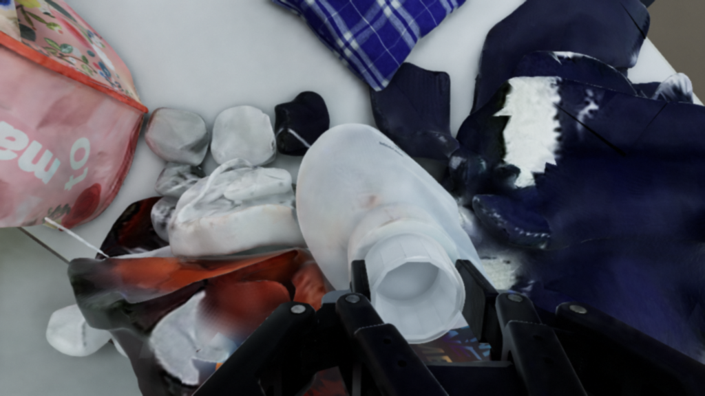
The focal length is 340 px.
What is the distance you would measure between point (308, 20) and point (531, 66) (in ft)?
0.881

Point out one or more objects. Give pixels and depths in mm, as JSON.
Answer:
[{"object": "laundry detergent jug", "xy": [372, 194], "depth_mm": 202}, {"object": "grey sock", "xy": [176, 136], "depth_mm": 423}, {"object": "black sock", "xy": [300, 113], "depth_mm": 411}, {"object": "white sock", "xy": [257, 141], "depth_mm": 416}, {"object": "white crumpled cloth", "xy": [249, 202], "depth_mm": 332}]

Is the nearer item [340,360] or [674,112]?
[340,360]

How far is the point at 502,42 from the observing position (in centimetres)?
41.3

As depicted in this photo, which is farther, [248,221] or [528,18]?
[528,18]

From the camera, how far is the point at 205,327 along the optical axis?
259 millimetres

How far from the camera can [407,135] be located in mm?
413

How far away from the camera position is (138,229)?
0.413m

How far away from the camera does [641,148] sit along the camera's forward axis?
1.120ft

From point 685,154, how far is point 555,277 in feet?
0.576

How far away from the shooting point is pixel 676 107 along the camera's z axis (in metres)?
0.343

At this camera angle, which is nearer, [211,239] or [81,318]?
[211,239]

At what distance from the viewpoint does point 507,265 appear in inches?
15.53

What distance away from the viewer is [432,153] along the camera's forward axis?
0.400m

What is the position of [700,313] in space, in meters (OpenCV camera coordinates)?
(0.395, 0.131, 0.380)

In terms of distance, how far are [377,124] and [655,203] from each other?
30.7cm

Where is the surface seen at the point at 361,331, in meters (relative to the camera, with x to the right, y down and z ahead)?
(0.003, 0.037, 0.093)

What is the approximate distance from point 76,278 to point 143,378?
101 millimetres
